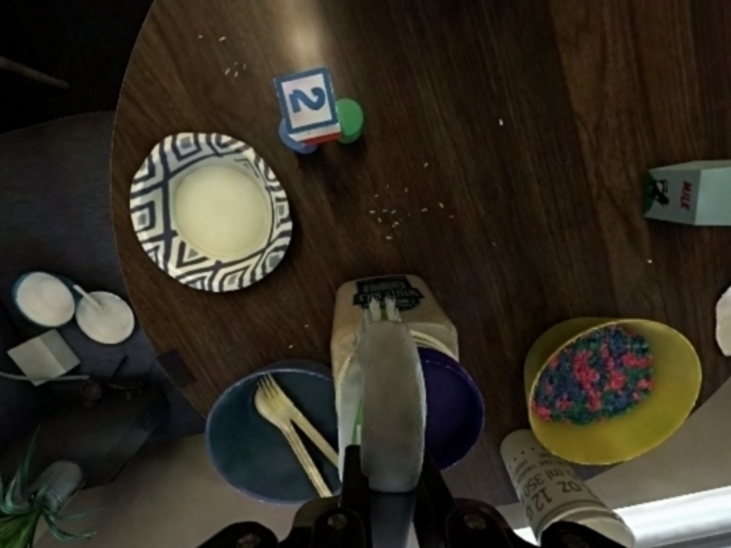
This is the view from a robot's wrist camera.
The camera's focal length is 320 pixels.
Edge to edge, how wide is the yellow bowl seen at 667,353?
18.4 cm
